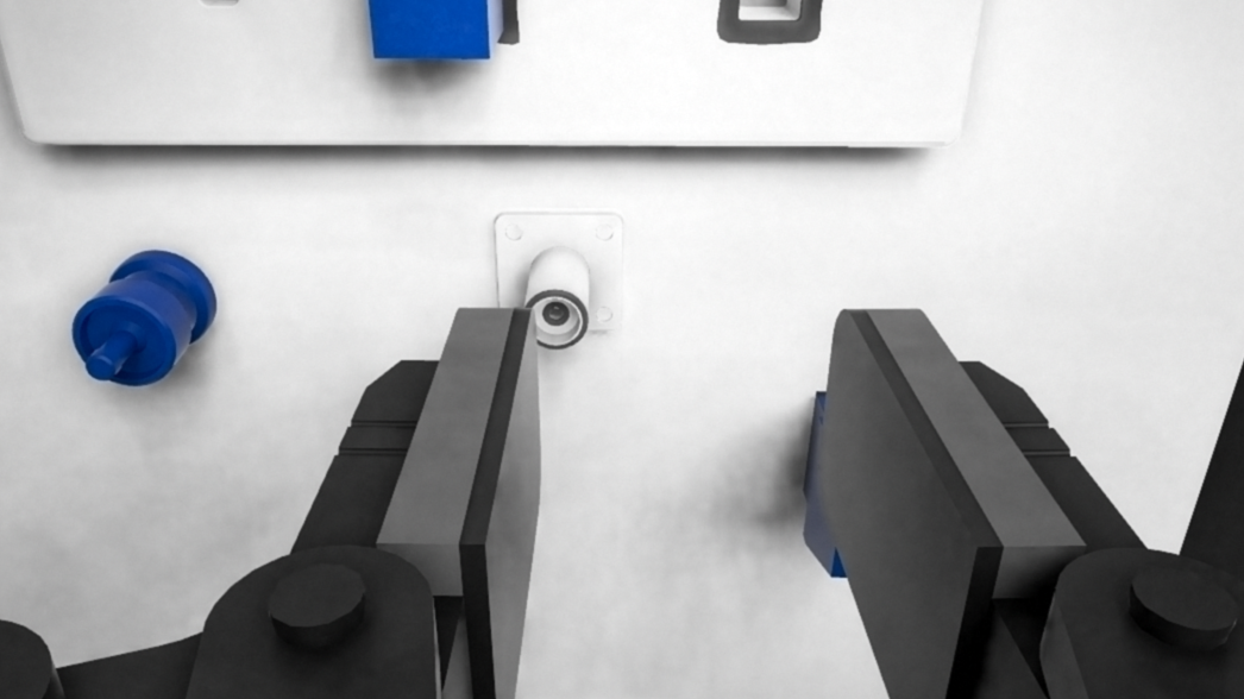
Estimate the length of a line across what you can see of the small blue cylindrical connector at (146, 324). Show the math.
Actual size ≈ 1.3 cm
Edges: (105, 285), (181, 356)
Size in pixels = √((181 - 105)² + (356 - 285)²) = 104 px
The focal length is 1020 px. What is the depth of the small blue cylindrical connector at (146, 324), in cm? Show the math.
Depth = focal length · actual size / size in pixels = 1020 · 1.3 / 104 = 12.8 cm
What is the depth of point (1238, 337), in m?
0.149
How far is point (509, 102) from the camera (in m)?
0.125
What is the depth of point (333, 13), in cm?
12.0
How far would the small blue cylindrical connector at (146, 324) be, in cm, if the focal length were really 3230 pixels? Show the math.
Depth = focal length · actual size / size in pixels = 3230 · 1.3 / 104 = 40.4 cm
